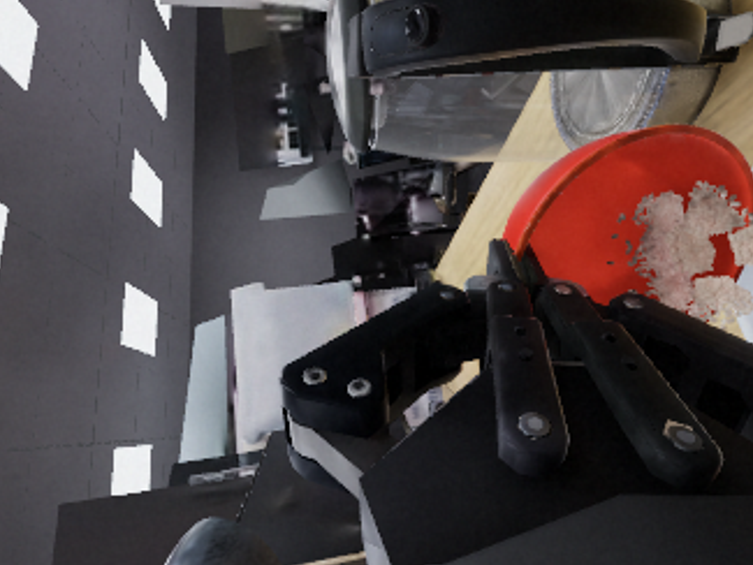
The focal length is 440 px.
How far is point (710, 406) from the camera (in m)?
0.115
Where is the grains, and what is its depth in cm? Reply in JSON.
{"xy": [696, 258], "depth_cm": 18.6}
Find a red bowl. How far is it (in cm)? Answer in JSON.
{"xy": [649, 163], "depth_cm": 18.8}
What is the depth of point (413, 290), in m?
1.421
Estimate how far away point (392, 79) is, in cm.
26.5
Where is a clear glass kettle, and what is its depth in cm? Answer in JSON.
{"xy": [654, 5], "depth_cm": 19.9}
